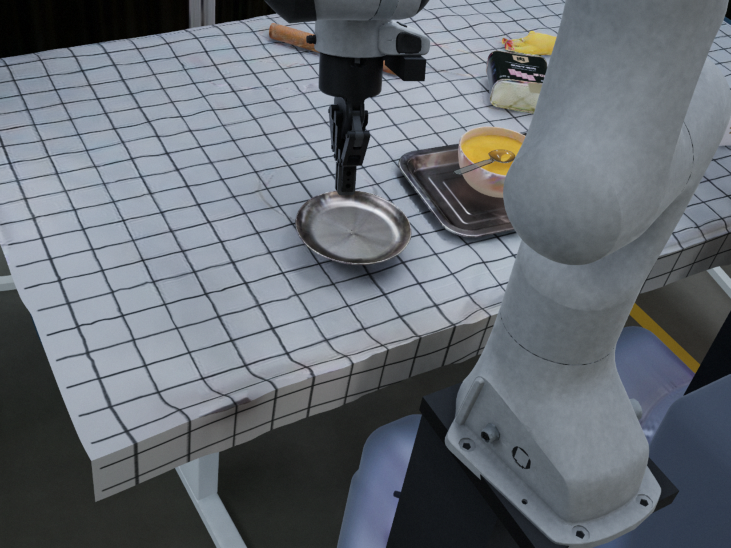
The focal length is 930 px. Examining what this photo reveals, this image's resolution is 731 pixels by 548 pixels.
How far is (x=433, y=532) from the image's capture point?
1.038 m

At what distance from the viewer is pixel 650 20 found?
2.002ft

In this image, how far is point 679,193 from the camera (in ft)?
2.332

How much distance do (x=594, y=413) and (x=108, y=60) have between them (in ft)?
2.976

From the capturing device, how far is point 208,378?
0.949 meters

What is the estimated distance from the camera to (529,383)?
83.5 cm

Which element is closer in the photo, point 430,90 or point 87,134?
point 87,134

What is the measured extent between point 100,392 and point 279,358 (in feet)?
0.608

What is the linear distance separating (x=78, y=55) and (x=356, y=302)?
2.048ft

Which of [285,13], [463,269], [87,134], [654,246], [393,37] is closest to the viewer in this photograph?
[654,246]

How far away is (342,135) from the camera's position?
3.613ft

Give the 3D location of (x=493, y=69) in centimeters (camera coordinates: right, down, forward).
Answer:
(19.5, -31.2, 141.2)

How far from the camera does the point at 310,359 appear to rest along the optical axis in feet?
3.241

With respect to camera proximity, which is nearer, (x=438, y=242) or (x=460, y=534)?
(x=460, y=534)

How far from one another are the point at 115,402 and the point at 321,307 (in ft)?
0.837

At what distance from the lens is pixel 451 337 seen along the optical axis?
1.065 meters

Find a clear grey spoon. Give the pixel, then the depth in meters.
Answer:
(495,156), 1.235 meters

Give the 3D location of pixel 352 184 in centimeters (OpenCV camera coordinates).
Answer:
(-1.6, -11.0, 113.3)

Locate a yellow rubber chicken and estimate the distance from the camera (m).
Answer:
(533,41), 1.549 m

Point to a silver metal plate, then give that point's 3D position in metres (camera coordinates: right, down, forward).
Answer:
[325, 221], at (-0.049, -0.063, 1.117)
